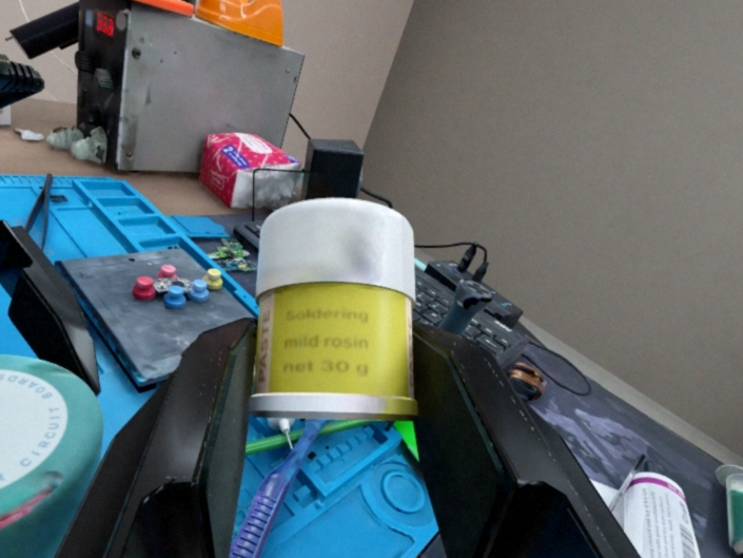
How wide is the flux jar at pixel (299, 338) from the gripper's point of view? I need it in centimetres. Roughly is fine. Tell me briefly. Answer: That'd be about 3 cm.
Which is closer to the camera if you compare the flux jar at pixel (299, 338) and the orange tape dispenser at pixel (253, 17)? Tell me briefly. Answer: The flux jar, by the look of it.
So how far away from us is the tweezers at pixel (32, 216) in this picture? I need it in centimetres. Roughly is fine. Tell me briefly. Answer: 34 cm from the camera.
